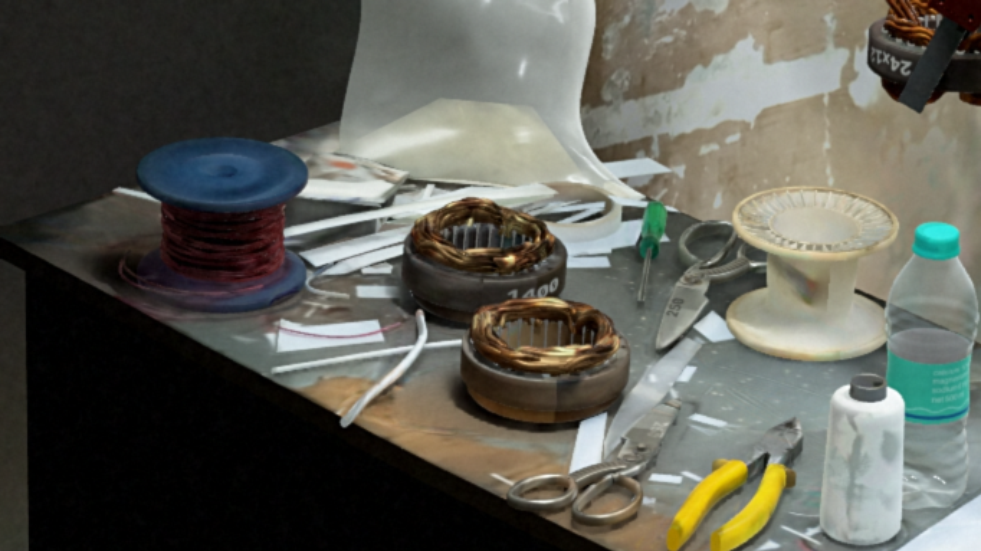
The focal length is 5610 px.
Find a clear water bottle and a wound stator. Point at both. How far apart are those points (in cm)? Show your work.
Clear water bottle: at (944, 344), depth ≈ 426.2 cm
Wound stator: at (545, 348), depth ≈ 442.2 cm
Gap in the image plane ≈ 30.8 cm
Depth gap = 442.2 − 426.2 = 16.0 cm
Distance = √(gap in the image plane² + depth gap²) = √(30.8² + 16.0²) = 34.7 cm
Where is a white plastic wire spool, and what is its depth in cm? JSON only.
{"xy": [822, 307], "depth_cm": 458.6}
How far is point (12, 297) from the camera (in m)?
5.674
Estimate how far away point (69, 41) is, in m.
5.475
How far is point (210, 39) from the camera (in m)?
5.307
